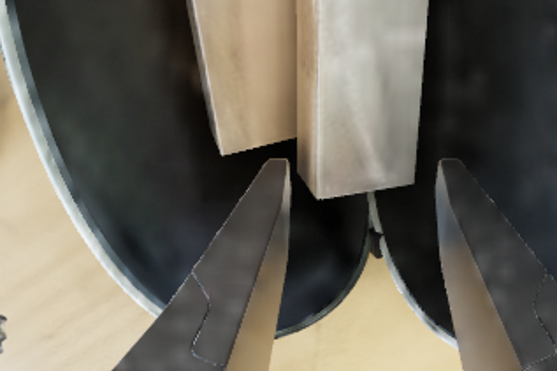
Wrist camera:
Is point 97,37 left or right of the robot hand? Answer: left
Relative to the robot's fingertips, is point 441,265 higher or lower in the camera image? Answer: lower
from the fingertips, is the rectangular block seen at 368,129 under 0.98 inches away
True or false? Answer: true
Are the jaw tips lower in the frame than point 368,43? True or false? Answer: true
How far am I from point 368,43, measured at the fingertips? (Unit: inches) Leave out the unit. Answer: 1.1
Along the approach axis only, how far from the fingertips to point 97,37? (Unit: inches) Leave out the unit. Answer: 0.8
